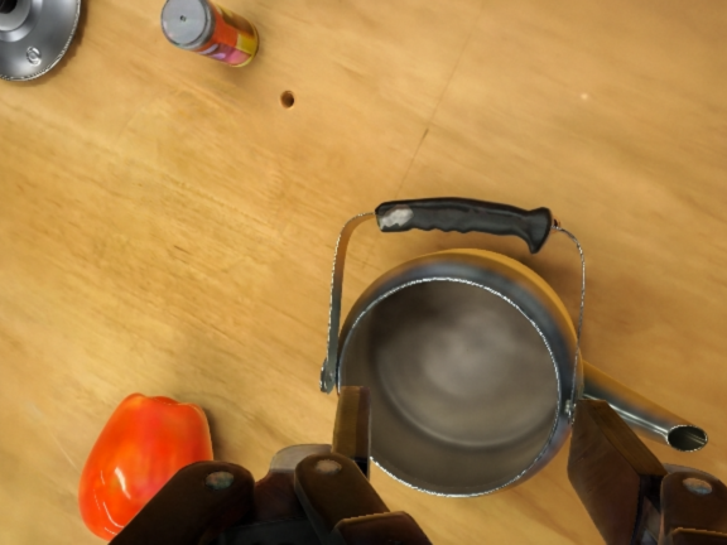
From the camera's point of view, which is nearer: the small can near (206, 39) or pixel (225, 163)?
the small can near (206, 39)
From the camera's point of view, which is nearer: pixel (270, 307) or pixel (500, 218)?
pixel (500, 218)
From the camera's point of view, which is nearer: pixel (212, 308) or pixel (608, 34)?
pixel (608, 34)
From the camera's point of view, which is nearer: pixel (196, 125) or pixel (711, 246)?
pixel (711, 246)
